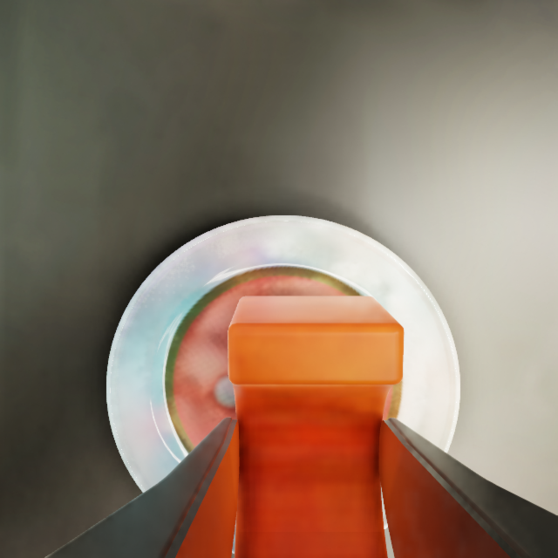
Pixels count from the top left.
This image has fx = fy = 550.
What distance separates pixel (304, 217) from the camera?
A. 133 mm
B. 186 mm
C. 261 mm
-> A
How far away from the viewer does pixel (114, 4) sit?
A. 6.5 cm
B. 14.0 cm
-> B
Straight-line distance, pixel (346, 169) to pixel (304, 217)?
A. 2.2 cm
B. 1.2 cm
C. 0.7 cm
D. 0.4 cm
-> A
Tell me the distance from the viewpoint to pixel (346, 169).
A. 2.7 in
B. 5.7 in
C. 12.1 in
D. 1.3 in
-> B
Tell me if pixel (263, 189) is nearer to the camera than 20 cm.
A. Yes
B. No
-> A
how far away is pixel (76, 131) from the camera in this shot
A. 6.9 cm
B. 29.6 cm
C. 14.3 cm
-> C
